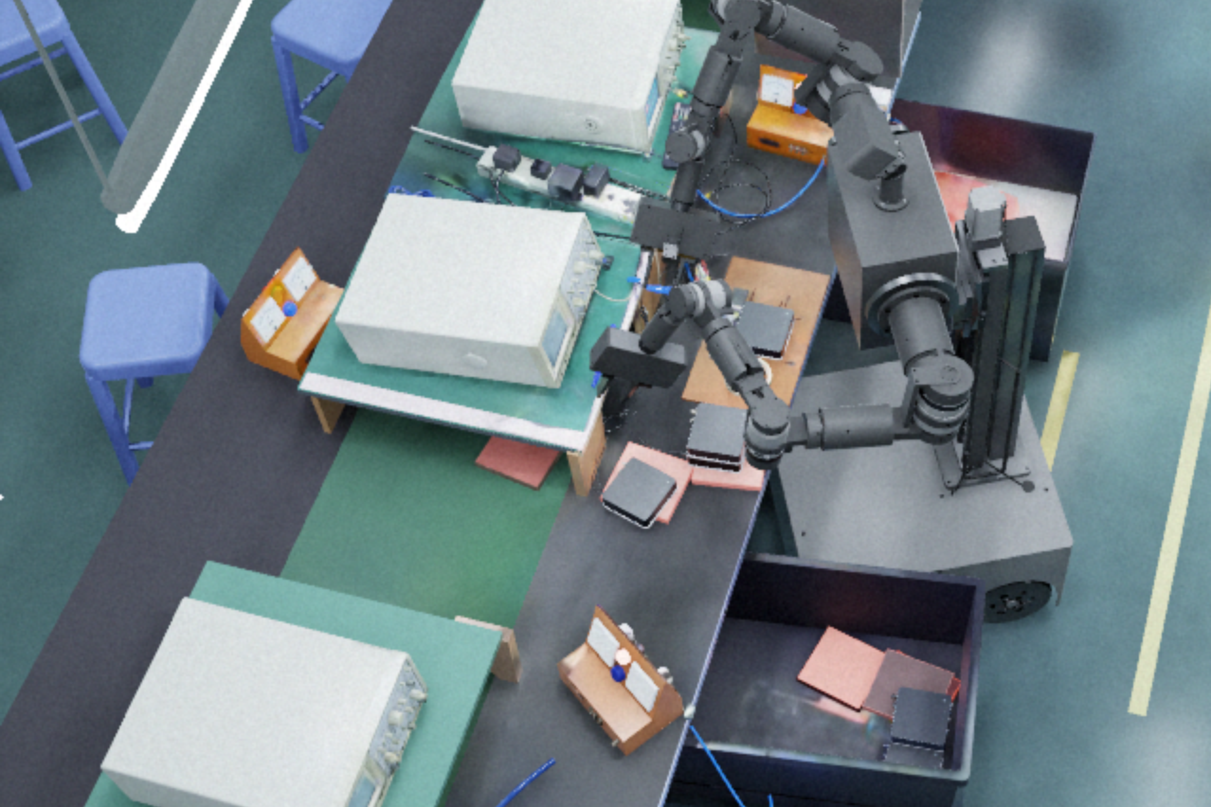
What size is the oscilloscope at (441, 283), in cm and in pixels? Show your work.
Real span ≈ 44.3 cm
Edges: (356, 272), (587, 303)
Span in pixels = √((587 − 356)² + (303 − 272)²) = 233 px
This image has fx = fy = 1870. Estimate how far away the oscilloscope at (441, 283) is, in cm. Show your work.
Depth = focal length × real span / span in pixels = 1870 × 44.3 / 233 = 355.5 cm
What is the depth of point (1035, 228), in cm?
348.6
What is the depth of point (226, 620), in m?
3.124
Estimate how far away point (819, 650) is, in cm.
377.2
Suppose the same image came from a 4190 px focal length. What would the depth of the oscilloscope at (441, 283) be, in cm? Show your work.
Depth = focal length × real span / span in pixels = 4190 × 44.3 / 233 = 796.6 cm
